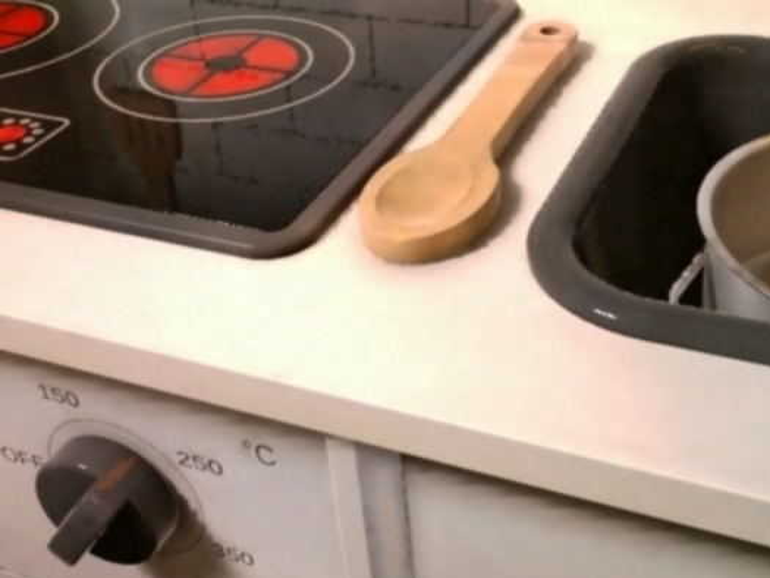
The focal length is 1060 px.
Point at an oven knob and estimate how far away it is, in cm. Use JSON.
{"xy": [123, 508], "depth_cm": 28.5}
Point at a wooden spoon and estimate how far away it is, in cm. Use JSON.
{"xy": [407, 191], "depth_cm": 29.4}
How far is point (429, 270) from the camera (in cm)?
27.3
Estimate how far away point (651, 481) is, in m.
0.214
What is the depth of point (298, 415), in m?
0.243
